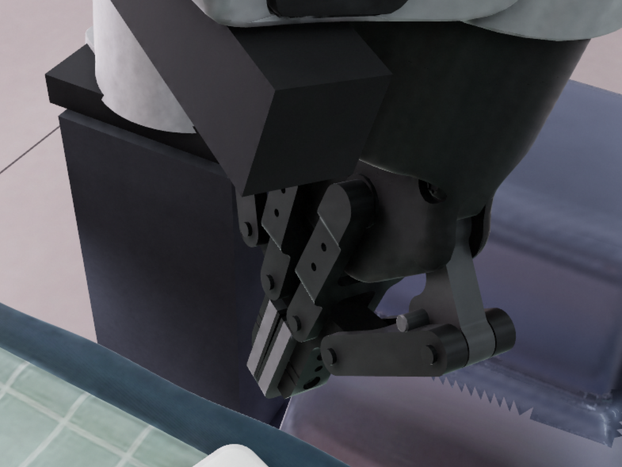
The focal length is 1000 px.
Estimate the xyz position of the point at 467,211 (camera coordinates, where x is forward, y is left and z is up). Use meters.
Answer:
(0.248, -0.039, 0.006)

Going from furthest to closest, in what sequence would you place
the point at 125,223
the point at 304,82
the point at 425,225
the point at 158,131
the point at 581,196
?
the point at 125,223 → the point at 158,131 → the point at 581,196 → the point at 425,225 → the point at 304,82

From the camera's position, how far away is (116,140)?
0.689 metres

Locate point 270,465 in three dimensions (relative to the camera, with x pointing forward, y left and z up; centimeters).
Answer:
(49.7, 2.0, -11.3)

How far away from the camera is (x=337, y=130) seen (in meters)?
0.183

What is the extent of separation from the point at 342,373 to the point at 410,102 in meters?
0.100

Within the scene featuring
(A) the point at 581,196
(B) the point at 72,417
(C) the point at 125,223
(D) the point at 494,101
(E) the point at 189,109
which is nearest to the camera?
(E) the point at 189,109

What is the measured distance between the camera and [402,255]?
0.257 m

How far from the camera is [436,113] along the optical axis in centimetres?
22.1

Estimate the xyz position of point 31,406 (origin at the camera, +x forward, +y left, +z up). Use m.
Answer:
(0.519, 0.141, -0.087)

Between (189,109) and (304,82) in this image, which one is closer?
(304,82)

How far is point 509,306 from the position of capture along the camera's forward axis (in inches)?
25.83

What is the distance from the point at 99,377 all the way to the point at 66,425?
0.033 m

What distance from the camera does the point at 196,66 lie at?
0.616 ft

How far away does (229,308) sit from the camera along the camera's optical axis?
74.4cm

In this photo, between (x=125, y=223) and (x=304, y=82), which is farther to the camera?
(x=125, y=223)

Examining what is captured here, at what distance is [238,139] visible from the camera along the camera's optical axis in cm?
18.0

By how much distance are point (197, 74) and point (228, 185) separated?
1.560 feet

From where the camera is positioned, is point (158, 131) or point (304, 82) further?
point (158, 131)

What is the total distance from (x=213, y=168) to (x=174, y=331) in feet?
0.603

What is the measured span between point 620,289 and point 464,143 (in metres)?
0.409

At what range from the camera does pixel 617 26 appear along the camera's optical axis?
21.1 cm

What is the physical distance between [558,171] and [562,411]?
164mm
